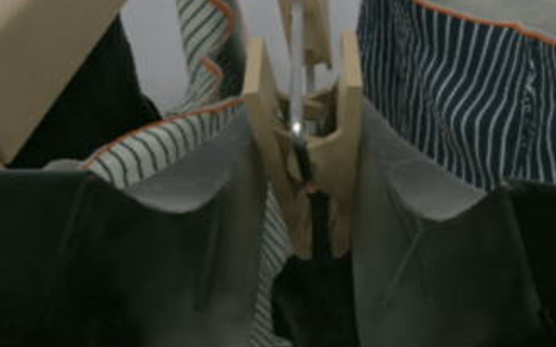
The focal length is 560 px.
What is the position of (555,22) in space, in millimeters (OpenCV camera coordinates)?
(111, -60, 211)

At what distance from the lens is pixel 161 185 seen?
0.280ft

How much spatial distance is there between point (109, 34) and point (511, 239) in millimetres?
346

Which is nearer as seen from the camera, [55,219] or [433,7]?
[55,219]

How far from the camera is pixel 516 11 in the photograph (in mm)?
229

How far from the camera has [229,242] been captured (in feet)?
0.310

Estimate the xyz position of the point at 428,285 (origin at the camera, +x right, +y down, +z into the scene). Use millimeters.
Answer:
(17, 12, 62)

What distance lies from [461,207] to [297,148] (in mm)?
40

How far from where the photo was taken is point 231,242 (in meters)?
0.096

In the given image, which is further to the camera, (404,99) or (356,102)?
(404,99)

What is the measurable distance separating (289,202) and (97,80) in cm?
23.9

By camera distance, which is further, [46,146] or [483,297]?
[46,146]

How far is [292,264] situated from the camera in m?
0.447

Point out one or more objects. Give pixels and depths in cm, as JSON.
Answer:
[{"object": "wooden hanger", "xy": [324, 154], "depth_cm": 11.8}]

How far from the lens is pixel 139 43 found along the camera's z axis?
1.989ft

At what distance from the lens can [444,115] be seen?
0.239m

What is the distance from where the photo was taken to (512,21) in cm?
21.9
